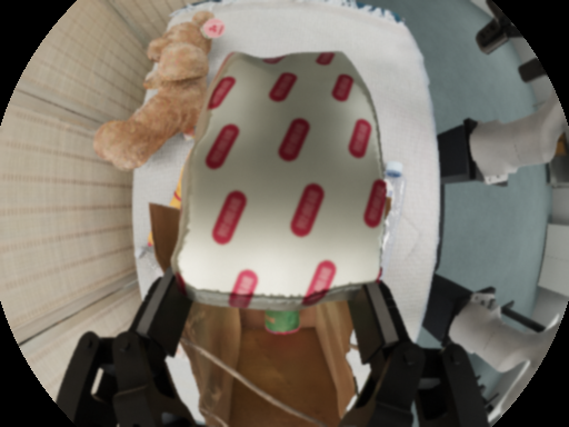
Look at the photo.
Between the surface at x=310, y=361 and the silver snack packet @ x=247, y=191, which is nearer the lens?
the silver snack packet @ x=247, y=191
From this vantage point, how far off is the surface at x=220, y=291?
approximately 7.0 centimeters
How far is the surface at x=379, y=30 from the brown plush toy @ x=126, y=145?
approximately 65.8 centimeters
